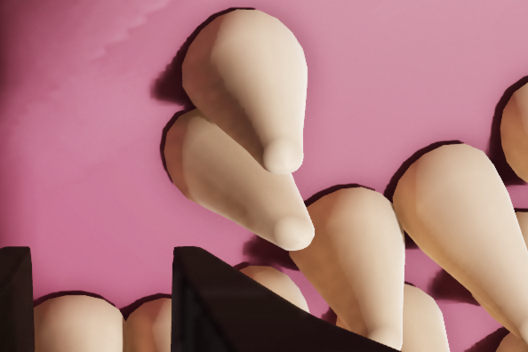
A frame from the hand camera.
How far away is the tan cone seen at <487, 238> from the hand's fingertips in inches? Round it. 3 in
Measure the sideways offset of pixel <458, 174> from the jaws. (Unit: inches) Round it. right 2 in
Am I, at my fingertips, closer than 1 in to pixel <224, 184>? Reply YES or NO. NO
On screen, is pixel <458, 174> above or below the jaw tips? above
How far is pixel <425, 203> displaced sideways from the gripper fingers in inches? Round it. right 2 in
